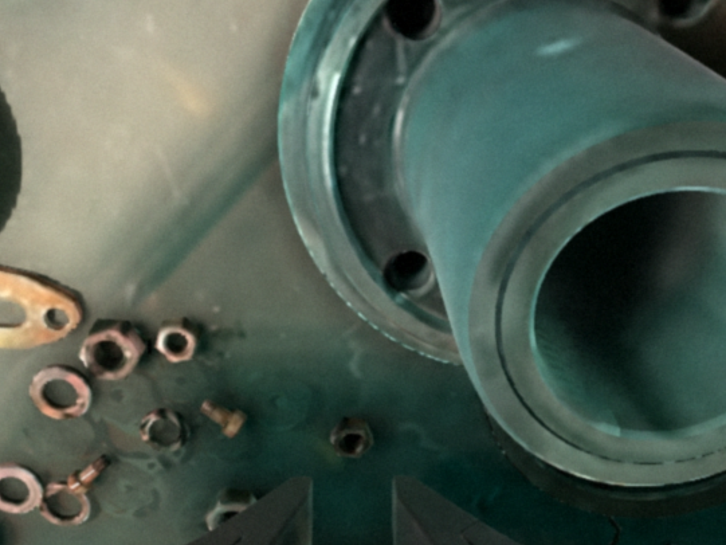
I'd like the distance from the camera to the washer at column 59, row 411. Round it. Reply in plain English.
Roughly 19 centimetres.
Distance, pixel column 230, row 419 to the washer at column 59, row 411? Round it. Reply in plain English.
roughly 4 centimetres
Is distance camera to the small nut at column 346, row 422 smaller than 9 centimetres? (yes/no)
No
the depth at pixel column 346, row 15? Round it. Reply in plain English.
It's roughly 14 centimetres from the lens.
